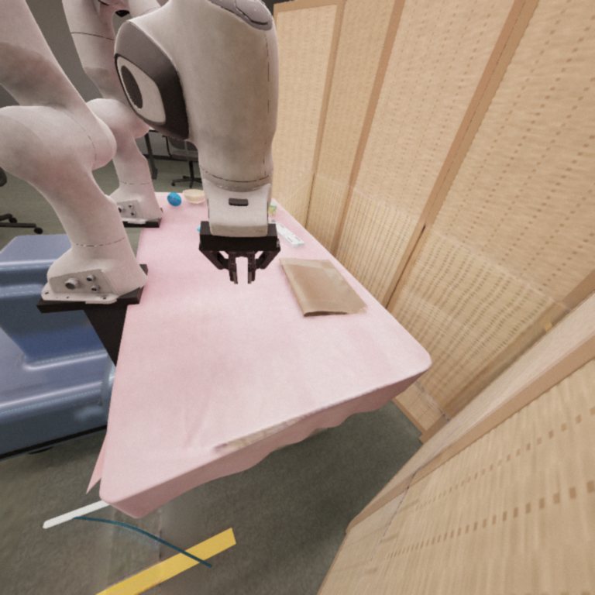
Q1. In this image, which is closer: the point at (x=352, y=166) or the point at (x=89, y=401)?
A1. the point at (x=89, y=401)

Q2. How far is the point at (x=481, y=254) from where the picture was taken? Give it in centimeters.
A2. 78.7 cm

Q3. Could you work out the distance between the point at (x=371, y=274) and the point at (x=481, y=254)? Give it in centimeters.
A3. 49.9 cm

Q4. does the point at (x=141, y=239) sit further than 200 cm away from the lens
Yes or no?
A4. no

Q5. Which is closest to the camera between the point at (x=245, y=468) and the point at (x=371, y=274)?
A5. the point at (x=245, y=468)

